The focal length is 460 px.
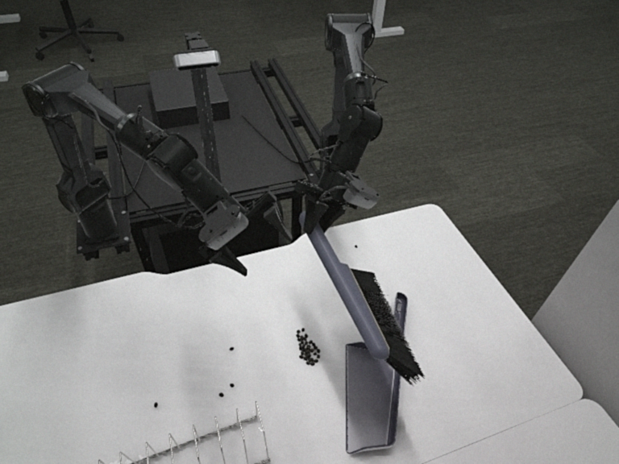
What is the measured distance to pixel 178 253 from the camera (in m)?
1.550

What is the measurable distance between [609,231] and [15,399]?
113.8 cm

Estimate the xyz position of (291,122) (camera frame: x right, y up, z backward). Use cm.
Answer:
(-5.9, 35.5, -148.2)

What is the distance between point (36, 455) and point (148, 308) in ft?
1.092

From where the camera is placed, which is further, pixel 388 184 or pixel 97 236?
pixel 388 184

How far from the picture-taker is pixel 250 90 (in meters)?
1.657

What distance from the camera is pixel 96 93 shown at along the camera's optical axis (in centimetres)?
75.1

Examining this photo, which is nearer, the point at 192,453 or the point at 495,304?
the point at 192,453

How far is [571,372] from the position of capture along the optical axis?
0.965 metres

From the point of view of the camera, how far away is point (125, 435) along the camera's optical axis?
0.832 metres

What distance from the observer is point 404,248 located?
3.843ft

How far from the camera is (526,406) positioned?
35.32 inches

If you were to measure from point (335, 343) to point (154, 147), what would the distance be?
0.546 meters

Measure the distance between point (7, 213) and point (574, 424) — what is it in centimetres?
245.5

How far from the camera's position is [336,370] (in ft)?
3.064

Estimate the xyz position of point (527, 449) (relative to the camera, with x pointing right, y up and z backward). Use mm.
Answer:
(403, -401, -841)

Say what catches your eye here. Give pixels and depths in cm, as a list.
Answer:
- grey purple brush (375, 324): 78.9 cm
- grey purple dustpan (369, 384): 91.3 cm
- silver wire rack (179, 445): 81.2 cm

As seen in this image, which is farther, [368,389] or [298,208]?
[298,208]
